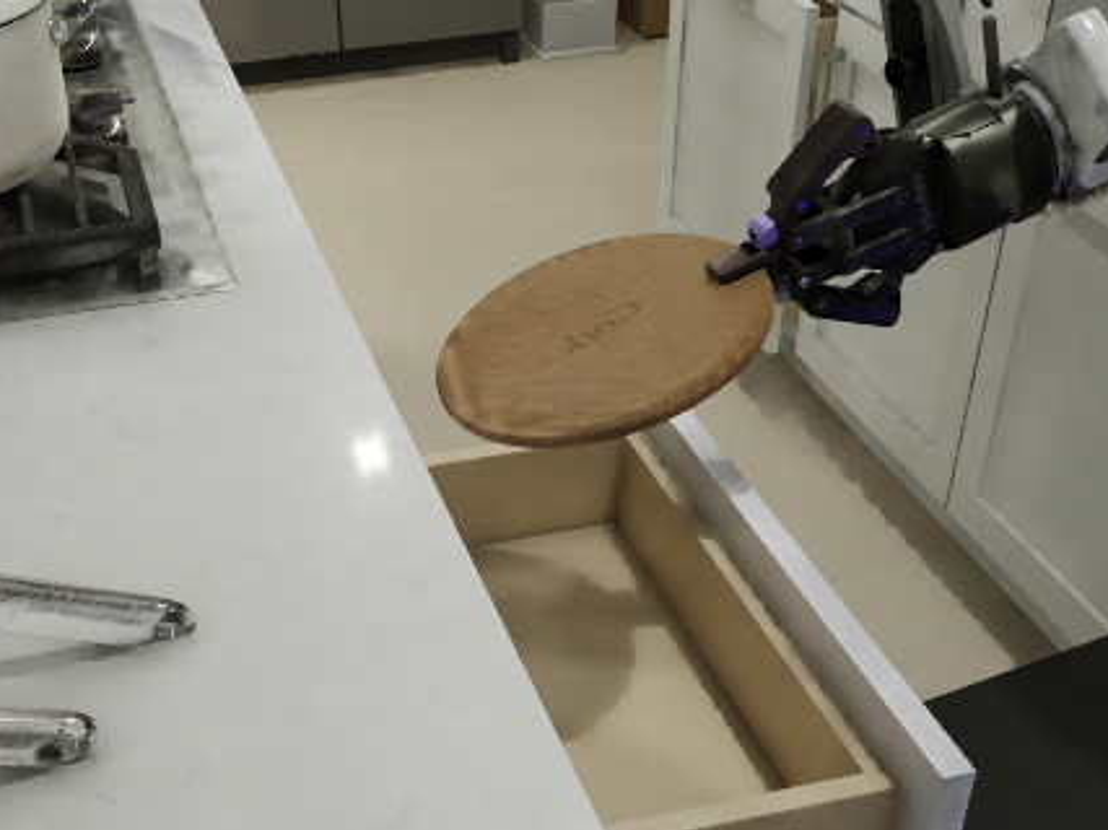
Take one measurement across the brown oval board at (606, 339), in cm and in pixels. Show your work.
Actual size ≈ 18.5 cm
Opposite edges: (438, 396), (771, 285)
Apparent size = √((771 - 438)² + (396 - 285)²) = 351 px
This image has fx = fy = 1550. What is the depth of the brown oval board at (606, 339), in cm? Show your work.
Distance = focal length × actual size / apparent size = 1550 × 18.5 / 351 = 81.7 cm
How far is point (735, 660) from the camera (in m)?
0.94
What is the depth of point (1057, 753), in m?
0.92
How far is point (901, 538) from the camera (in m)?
2.38
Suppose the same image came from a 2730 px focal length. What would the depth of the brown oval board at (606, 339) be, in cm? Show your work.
Distance = focal length × actual size / apparent size = 2730 × 18.5 / 351 = 143.9 cm
